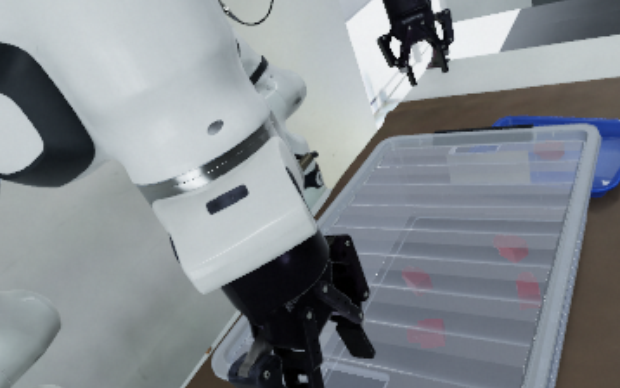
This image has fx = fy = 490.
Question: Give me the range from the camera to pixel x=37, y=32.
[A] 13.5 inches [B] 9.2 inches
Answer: B

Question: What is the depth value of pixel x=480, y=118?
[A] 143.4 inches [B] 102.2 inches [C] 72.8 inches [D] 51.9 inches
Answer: D

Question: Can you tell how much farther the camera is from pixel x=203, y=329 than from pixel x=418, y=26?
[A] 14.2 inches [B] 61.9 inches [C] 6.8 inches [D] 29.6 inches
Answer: D

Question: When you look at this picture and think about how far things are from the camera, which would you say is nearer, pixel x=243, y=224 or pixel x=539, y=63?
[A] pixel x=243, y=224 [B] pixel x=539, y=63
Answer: A

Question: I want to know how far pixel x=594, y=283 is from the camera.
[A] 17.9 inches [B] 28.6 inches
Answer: B

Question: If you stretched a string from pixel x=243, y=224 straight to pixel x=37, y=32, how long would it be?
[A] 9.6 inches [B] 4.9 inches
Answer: B

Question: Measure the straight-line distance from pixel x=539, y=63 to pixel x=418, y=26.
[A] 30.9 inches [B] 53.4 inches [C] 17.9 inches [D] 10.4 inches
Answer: A

